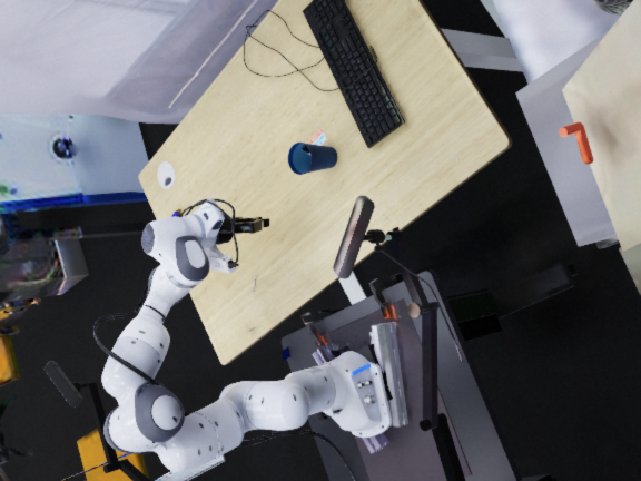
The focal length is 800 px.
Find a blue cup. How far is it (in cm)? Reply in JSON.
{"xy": [315, 163], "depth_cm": 210.1}
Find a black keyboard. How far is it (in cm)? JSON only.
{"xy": [360, 61], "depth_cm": 205.9}
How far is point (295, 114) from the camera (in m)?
2.275
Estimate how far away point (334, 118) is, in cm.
217.0
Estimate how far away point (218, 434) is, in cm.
170.7
